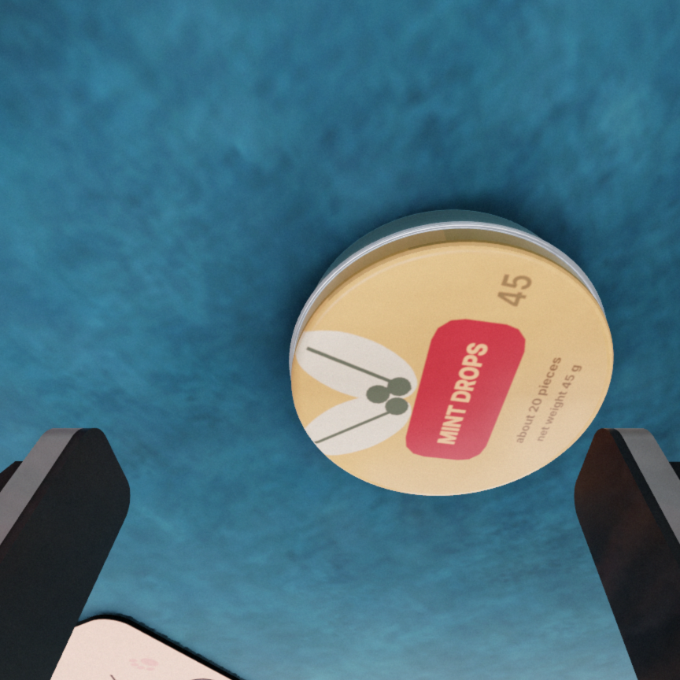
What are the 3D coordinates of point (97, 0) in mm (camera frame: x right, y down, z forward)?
(-44, -63, 99)

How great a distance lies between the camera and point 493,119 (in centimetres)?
10.4

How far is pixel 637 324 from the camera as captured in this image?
5.06 inches

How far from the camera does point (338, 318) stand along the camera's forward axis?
10.4 centimetres

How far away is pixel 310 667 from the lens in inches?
9.91

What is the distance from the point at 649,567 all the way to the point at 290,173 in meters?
0.100

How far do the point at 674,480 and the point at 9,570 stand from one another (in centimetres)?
9.2

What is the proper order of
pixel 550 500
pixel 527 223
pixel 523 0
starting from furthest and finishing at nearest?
pixel 550 500
pixel 527 223
pixel 523 0

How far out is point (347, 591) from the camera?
20.9 centimetres

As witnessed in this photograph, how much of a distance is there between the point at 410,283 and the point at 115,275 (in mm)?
78

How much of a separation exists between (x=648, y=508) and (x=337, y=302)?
0.214ft

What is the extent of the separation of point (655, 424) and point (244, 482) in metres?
0.137

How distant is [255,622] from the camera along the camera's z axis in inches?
8.96

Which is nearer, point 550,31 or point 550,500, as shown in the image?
point 550,31

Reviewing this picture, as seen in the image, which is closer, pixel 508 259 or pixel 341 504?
pixel 508 259

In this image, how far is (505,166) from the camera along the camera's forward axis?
0.358 feet

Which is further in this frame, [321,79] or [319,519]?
[319,519]

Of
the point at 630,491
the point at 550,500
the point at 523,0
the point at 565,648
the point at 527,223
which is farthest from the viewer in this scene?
the point at 565,648

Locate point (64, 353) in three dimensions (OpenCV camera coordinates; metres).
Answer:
(-0.077, 0.004, 0.145)

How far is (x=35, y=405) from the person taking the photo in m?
0.157

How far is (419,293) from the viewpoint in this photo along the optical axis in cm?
10.0

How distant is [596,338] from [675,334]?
0.150 feet

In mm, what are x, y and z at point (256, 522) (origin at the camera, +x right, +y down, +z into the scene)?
(-31, 69, 185)
